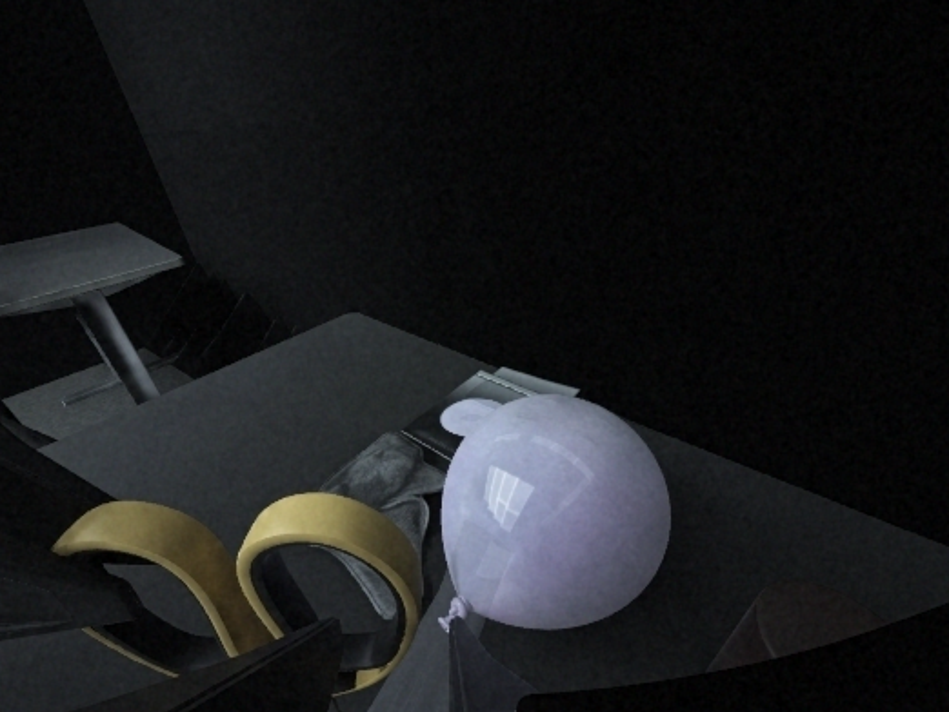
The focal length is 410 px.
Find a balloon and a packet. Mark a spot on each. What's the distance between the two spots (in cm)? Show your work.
Balloon: pixel (537, 467), depth ≈ 26.9 cm
Packet: pixel (506, 373), depth ≈ 62.9 cm
Gap in the image plane ≈ 5.7 cm
Depth gap = 62.9 - 26.9 = 36.0 cm
Distance = √(gap in the image plane² + depth gap²) = √(5.7² + 36.0²) = 36.4 cm
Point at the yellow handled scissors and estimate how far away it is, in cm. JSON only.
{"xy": [179, 654], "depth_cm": 11.7}
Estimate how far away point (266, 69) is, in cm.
128.7
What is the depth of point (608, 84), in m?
0.670
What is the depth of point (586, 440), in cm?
27.8
